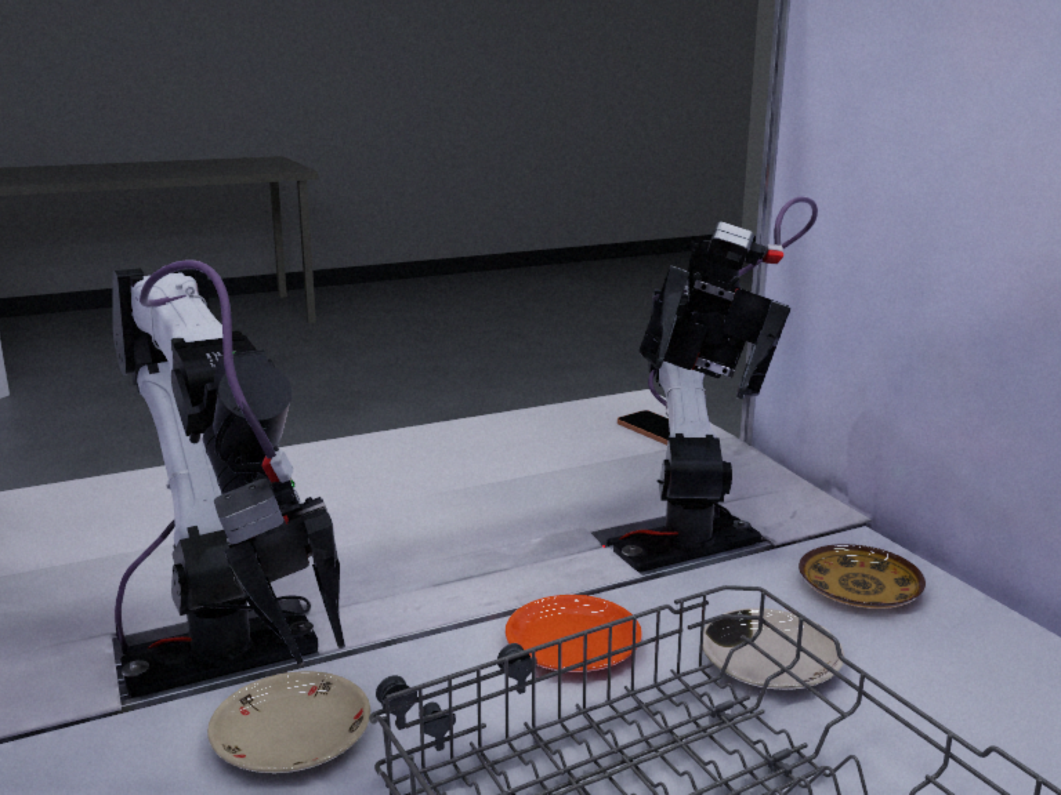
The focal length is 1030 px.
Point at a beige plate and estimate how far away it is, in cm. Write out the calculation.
Position in the image: (293, 712)
Endpoints: (208, 738), (370, 706)
Apparent size = √((370 - 208)² + (738 - 706)²) = 165 px
Actual size ≈ 15.2 cm
Depth = focal length · actual size / apparent size = 1030 · 15.2 / 165 = 94.9 cm
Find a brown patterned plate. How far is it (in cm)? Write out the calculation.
Position in the image: (893, 587)
Endpoints: (798, 567), (925, 585)
Apparent size = √((925 - 798)² + (585 - 567)²) = 128 px
Actual size ≈ 15.1 cm
Depth = focal length · actual size / apparent size = 1030 · 15.1 / 128 = 121.5 cm
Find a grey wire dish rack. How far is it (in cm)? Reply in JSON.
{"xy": [398, 701], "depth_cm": 91.3}
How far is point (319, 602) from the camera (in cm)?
123.0
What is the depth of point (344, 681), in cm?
105.6
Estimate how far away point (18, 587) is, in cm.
124.9
